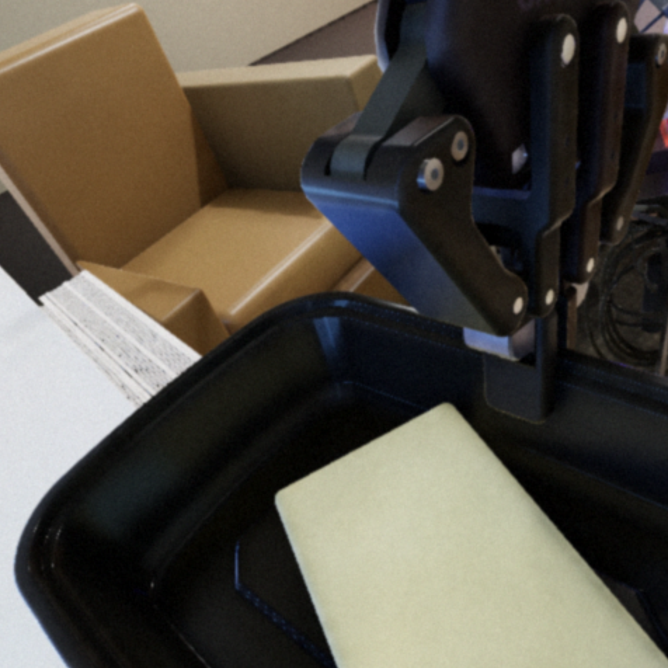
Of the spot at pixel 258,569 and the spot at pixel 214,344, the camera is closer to the spot at pixel 258,569.
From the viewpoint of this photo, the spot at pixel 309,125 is 1.374 m away.
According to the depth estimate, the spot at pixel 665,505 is 0.160 m from the camera.
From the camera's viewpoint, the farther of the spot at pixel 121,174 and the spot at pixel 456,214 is the spot at pixel 121,174.
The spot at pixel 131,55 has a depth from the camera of 1.454 m.
